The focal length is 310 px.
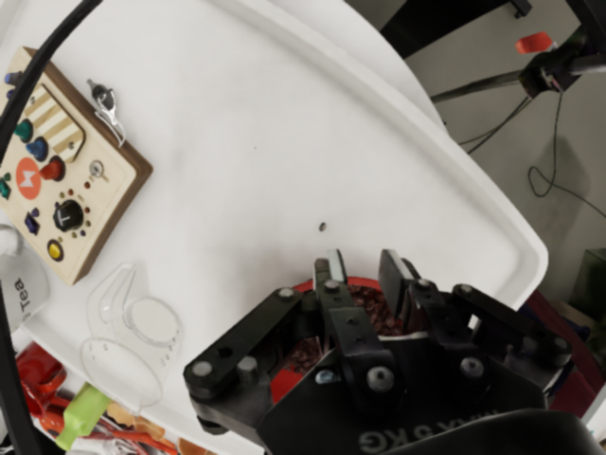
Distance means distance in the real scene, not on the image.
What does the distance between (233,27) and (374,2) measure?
2.836 feet

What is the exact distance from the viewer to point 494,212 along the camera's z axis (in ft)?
0.782

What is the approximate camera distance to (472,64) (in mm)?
852

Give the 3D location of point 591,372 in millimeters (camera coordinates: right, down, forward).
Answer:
(726, 364, 476)

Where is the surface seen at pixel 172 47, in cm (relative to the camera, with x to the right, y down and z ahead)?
(-10.5, -14.5, 20.6)

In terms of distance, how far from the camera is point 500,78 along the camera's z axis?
24.1 centimetres

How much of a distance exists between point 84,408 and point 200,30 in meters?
0.418

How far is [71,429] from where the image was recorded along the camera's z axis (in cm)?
23.5

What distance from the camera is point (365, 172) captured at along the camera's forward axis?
0.794ft

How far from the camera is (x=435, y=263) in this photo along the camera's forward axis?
0.268m

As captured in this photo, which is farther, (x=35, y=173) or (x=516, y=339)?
(x=35, y=173)

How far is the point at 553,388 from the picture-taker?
0.887 metres

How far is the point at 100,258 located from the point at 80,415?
20.0cm

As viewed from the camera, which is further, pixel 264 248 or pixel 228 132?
pixel 264 248

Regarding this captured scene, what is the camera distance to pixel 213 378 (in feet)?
0.246

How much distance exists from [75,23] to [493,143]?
118.0cm

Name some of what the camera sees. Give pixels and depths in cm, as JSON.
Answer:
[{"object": "green bottle", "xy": [84, 415], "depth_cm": 25.4}, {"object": "clear plastic pitcher", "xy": [150, 336], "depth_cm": 22.5}, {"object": "wooden busy board", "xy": [52, 208], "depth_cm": 21.5}]

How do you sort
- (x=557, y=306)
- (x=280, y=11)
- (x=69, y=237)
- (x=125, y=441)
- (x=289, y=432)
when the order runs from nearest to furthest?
(x=289, y=432), (x=280, y=11), (x=69, y=237), (x=125, y=441), (x=557, y=306)
